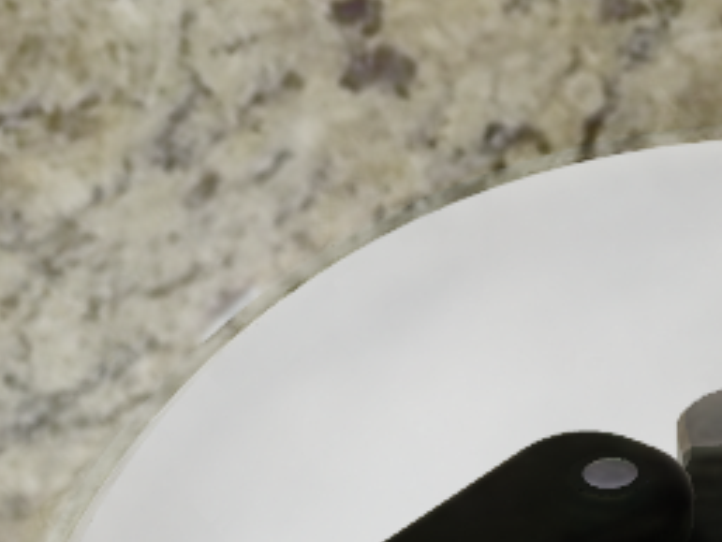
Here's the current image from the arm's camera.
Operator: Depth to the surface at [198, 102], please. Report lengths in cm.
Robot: Looks like 29 cm.
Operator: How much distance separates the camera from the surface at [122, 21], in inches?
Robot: Looks like 12 in.
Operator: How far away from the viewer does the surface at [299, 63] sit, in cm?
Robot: It's 29 cm away.
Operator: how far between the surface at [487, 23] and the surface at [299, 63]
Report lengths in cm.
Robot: Close to 3 cm.
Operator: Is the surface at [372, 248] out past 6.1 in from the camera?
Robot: Yes.
